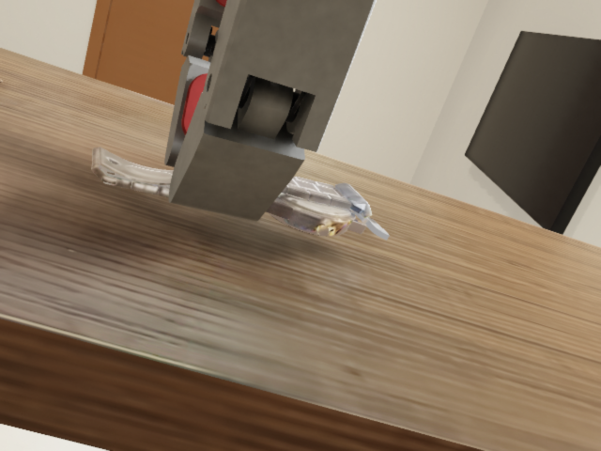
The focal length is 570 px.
Q1. Give me the depth of the silver wristwatch @ (329, 200).
A1. About 24.5 centimeters.

Q2. closer one? point (576, 153) / point (257, 57)
A2. Point (257, 57).

Q3. Tell me the distance from the viewpoint to point (362, 13).
A3. About 16.2 centimeters.

Q4. Calculate the distance from the silver wristwatch @ (329, 200) to point (196, 161).
A4. About 7.6 centimeters.

Q5. For this image, determine the depth of point (271, 10).
A5. About 15.6 centimeters.

Q6. Point (576, 153) to point (504, 170), how far?
A6. About 42.9 centimeters.

Q7. Estimate depth: point (288, 29).
A7. About 15.9 centimeters.

